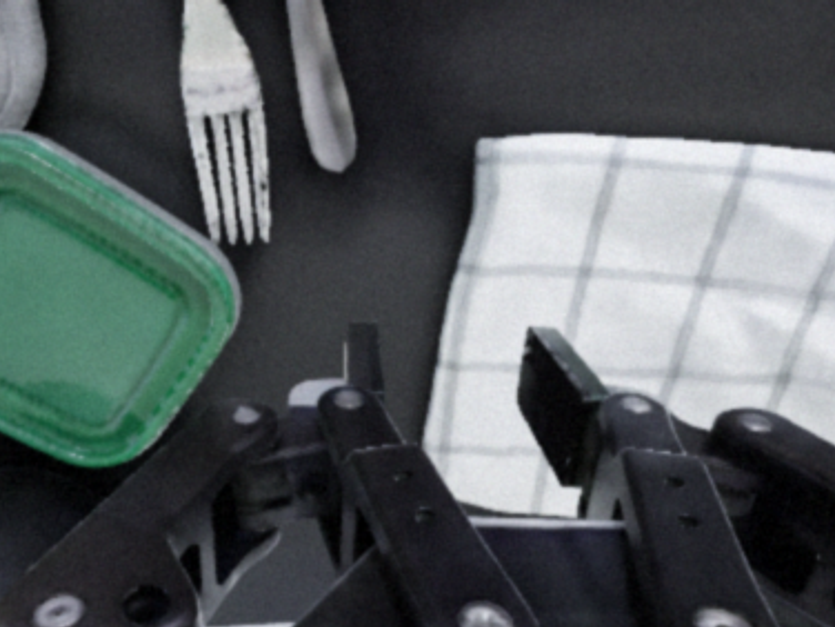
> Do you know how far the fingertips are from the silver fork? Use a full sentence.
Distance from the claw tips to the silver fork is estimated at 11.0 centimeters.
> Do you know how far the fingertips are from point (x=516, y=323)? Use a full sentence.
Distance from the claw tips to point (x=516, y=323) is estimated at 6.9 centimeters.
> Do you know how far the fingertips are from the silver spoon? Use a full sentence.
Distance from the claw tips to the silver spoon is estimated at 9.7 centimeters.
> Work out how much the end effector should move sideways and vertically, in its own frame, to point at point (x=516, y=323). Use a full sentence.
In the gripper frame, pointing the fingers straight at point (x=516, y=323) calls for a shift of 3.4 centimeters right and 1.5 centimeters down.
